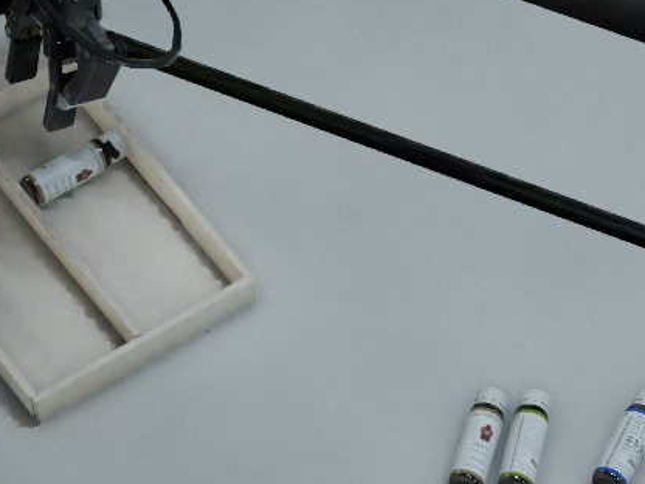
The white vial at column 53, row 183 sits 9 feet from the camera.
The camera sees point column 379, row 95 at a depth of 9 feet.
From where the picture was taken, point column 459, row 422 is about 8 feet away.
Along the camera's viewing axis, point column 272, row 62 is 9 feet out.
